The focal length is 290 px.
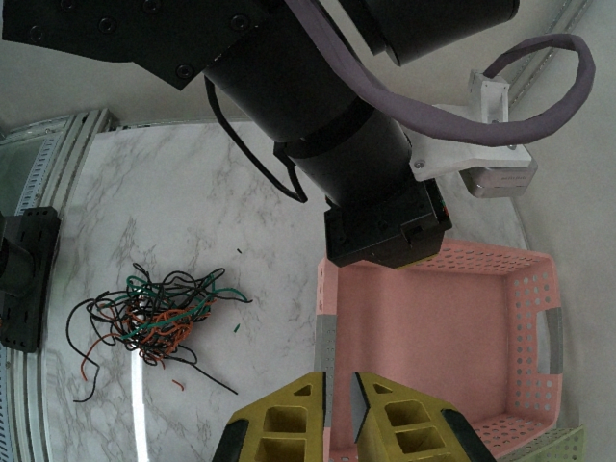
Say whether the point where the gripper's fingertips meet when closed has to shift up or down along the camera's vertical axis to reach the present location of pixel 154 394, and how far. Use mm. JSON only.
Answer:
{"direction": "down", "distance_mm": 122}

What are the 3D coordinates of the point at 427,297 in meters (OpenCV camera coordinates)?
(0.134, 0.075, 0.302)

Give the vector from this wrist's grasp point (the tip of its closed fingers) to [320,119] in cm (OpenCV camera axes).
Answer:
(-0.6, -9.6, 1.0)

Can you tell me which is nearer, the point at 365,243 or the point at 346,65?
the point at 346,65

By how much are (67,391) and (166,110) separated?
1.502 ft

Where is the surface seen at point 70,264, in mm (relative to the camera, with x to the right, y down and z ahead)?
(-307, 43, 290)

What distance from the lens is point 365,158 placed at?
12.7 cm

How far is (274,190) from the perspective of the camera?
1.213ft

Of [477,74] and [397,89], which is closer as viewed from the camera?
[477,74]

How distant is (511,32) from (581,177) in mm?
253

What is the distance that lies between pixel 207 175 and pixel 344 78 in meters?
0.332

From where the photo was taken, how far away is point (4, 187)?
0.313 m

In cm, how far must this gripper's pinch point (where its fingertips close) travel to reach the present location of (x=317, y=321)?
9.9

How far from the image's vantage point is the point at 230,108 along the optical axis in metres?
0.463

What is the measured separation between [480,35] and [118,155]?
1.918 ft

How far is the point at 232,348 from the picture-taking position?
0.284 m

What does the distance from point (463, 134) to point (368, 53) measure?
40.2 cm

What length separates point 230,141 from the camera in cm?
39.5

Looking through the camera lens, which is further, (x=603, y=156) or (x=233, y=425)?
(x=603, y=156)

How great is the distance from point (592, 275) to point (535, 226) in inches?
5.73

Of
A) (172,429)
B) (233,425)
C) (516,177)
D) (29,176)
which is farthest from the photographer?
(29,176)

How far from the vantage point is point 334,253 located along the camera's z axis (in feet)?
0.515

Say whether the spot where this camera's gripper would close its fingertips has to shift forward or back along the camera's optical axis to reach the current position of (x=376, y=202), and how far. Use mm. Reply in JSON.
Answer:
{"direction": "forward", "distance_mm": 49}

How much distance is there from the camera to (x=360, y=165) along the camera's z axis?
129mm

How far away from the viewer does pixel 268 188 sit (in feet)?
1.213

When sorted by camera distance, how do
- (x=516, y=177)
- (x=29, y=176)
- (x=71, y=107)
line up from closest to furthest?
1. (x=516, y=177)
2. (x=29, y=176)
3. (x=71, y=107)

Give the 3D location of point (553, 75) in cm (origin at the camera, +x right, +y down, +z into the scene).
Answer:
(41.0, -25.9, 31.5)
